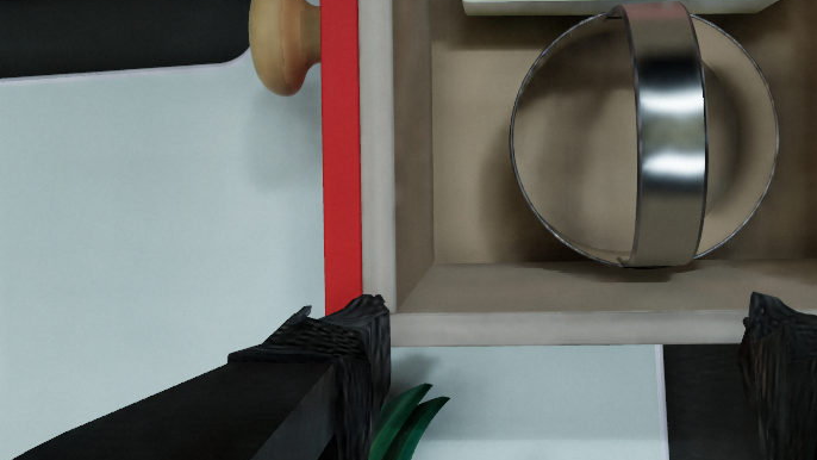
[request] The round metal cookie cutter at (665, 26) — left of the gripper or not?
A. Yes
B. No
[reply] B. No
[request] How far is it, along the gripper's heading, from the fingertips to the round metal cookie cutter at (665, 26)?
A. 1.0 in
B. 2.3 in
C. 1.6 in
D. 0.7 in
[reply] B. 2.3 in
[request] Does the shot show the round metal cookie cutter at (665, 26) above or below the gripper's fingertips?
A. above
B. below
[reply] A. above
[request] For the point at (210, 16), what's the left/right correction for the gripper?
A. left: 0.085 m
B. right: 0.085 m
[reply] A. left: 0.085 m
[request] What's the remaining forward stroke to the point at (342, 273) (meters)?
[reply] 0.021 m
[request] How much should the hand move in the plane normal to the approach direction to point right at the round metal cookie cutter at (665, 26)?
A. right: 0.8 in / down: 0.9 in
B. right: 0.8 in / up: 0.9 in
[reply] B. right: 0.8 in / up: 0.9 in
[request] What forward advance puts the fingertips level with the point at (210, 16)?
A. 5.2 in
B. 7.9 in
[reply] A. 5.2 in
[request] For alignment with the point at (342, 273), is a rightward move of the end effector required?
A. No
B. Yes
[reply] A. No
